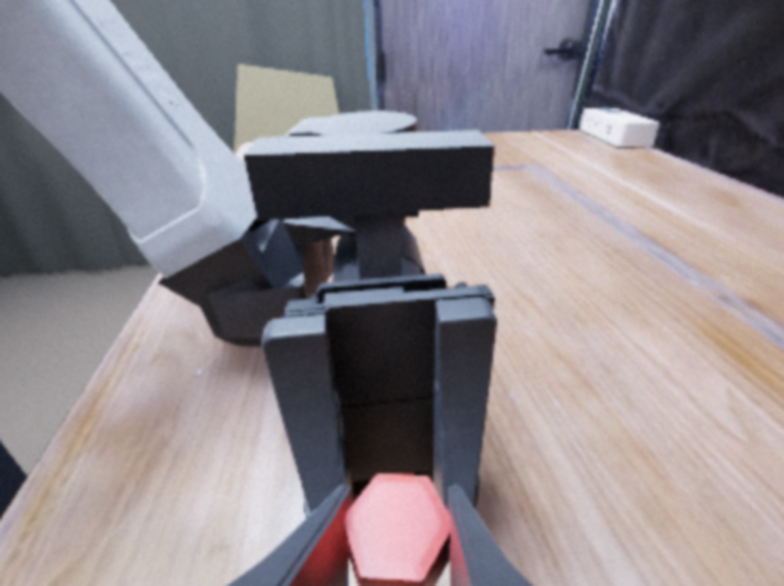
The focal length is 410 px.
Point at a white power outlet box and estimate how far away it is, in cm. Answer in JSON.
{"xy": [634, 132], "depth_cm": 72.9}
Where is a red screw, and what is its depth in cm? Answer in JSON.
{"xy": [415, 525], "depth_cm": 8.9}
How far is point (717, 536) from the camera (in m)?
0.183
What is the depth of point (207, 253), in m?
0.213
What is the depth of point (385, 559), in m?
0.084
